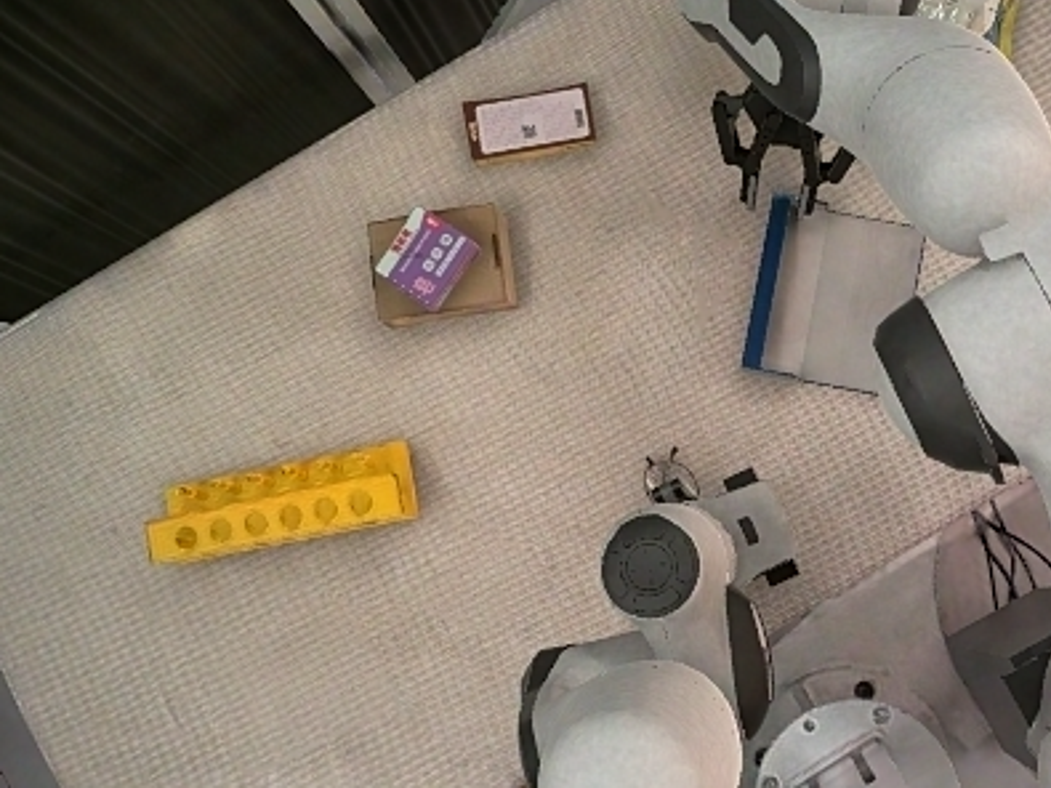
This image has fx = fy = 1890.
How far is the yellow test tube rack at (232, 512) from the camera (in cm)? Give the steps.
True span ≈ 22.6 cm
Edges: (146, 531), (412, 478)
Apparent span = √((412 - 146)² + (531 - 478)²) = 271 px
Depth = focal length · true span / apparent span = 1890 · 22.6 / 271 = 157.6 cm
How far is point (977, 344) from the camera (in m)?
1.084
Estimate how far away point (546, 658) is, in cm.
134.8
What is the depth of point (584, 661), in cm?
133.5
